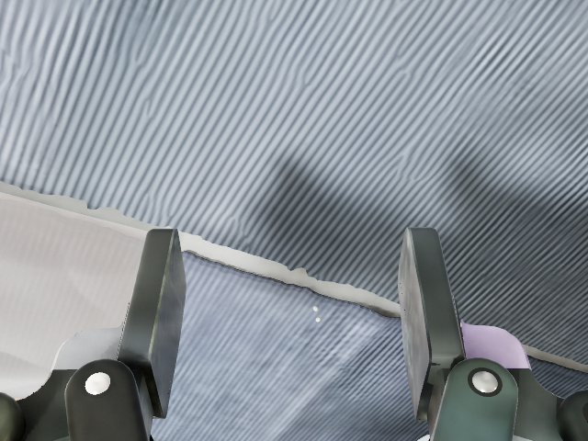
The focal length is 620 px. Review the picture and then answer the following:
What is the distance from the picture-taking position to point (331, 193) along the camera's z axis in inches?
8.87

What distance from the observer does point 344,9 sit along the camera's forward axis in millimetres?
180

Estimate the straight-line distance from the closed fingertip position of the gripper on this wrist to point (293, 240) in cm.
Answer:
8.8

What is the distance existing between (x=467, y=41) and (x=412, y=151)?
1.64 inches

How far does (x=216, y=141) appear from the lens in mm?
208

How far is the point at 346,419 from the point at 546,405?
0.762 ft

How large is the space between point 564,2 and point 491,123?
0.043m

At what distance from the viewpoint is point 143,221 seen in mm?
230

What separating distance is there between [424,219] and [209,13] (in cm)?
11.0

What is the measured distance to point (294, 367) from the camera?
296 millimetres

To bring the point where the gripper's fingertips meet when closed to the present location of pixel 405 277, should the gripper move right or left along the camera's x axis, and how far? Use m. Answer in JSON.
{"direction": "right", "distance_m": 0.026}

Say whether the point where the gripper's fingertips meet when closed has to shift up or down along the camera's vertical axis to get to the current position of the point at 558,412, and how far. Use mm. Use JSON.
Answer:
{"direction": "down", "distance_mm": 26}

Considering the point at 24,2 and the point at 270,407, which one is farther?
the point at 270,407

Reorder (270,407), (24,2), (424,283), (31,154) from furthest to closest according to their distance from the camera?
(270,407) → (31,154) → (24,2) → (424,283)

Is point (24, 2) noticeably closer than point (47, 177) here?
Yes

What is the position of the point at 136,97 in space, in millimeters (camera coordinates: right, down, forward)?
(-49, -38, 195)

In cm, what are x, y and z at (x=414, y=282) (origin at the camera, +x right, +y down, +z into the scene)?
(2.5, 1.3, 13.1)

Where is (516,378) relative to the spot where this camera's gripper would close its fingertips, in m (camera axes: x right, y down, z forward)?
(0.041, 0.022, -0.038)

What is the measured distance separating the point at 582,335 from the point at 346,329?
113 millimetres

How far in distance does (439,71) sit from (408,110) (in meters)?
0.016

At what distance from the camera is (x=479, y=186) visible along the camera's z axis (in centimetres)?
22.7

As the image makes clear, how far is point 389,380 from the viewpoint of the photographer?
308mm

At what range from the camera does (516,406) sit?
105 millimetres

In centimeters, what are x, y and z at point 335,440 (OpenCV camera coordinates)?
(2.3, 12.2, 34.4)

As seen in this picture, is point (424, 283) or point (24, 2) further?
point (24, 2)

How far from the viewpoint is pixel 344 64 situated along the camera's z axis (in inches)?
7.54

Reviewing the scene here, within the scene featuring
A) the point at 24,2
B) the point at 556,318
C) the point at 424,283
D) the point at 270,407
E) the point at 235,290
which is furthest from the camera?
the point at 270,407
